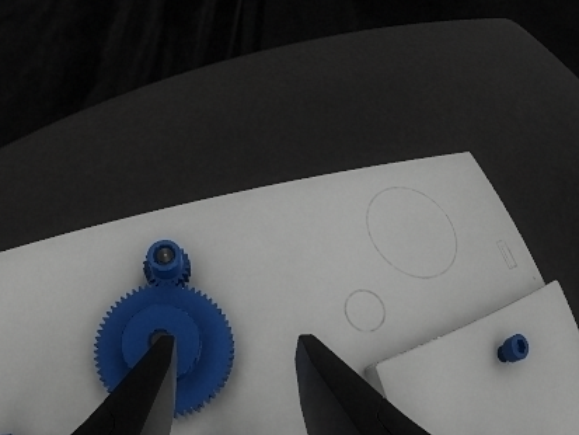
What is the distance between pixel (219, 121) and pixel (533, 221), measured point to point?
(A) 13.1cm (B) 24.6cm
B

Need to know the nearer one: pixel (533, 221) or the small blue gear at (161, 272).
(A) the small blue gear at (161, 272) (B) pixel (533, 221)
A

How far is the small blue gear at (161, 272) from the large blue gear at (215, 337)?
(A) 12.1cm (B) 6.7cm (C) 3.7cm (D) 2.1cm
C

What distance is the large blue gear at (215, 337) from the camera at?
(A) 32.0cm (B) 125.7cm (C) 63.4cm (D) 16.1cm
D

What's the range from the camera to pixel (313, 201)?
(A) 44.8cm (B) 22.3cm (C) 31.6cm
B

please estimate depth for pixel (132, 211)
(A) 20.8cm (B) 10.1cm
A

Looking at this photo, is pixel (576, 87) or pixel (163, 136) farther from where the picture was taken?
(A) pixel (163, 136) (B) pixel (576, 87)
B

How far is pixel (313, 201) located from pixel (132, 211)?
(A) 10.3cm (B) 17.4cm
A

